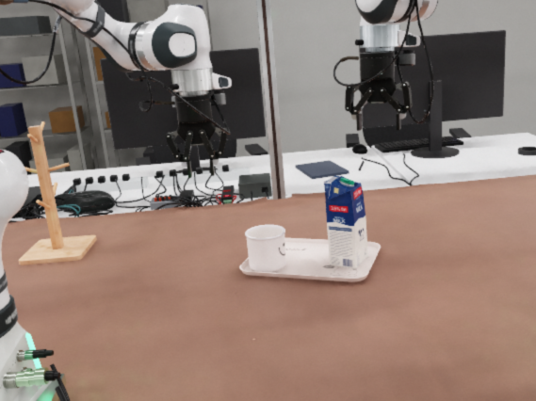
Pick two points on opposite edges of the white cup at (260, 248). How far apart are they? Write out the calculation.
True size ~ 8.7 cm
Endpoints: (247, 249), (285, 247)
Size in pixels = sqrt((285 - 247)**2 + (249 - 247)**2) = 38 px
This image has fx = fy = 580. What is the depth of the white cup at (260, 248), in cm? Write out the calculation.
Depth = focal length * true size / size in pixels = 580 * 8.7 / 38 = 132.8 cm
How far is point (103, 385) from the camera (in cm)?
97.0
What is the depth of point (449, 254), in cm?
140.1
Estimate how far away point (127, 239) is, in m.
1.652
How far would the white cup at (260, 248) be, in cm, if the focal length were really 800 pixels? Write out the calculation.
Depth = focal length * true size / size in pixels = 800 * 8.7 / 38 = 183.2 cm
